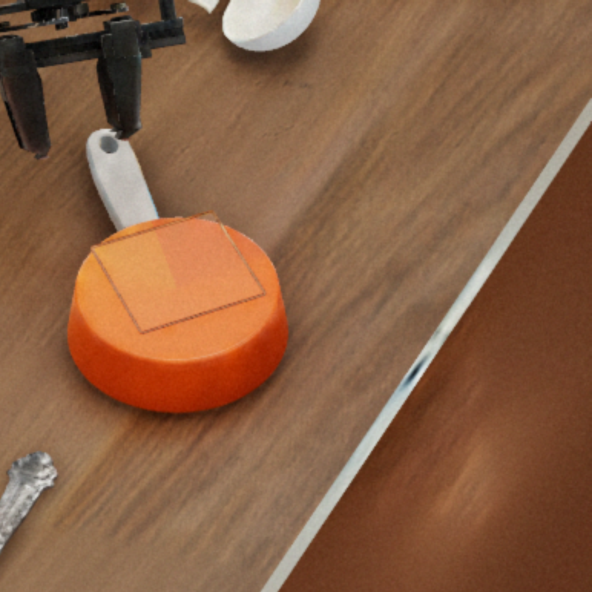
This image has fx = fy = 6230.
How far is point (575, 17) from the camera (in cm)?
270.3
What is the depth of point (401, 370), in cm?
255.9
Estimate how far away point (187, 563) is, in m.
2.49
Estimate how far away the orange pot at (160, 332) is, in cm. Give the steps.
Physical size ≈ 8.2 cm
Edges: (81, 265), (278, 285)
Size in pixels = sqrt((278 - 81)^2 + (285 - 265)^2) = 198 px
Distance = focal length * physical size / size in pixels = 6230 * 8.2 / 198 = 258.0 cm
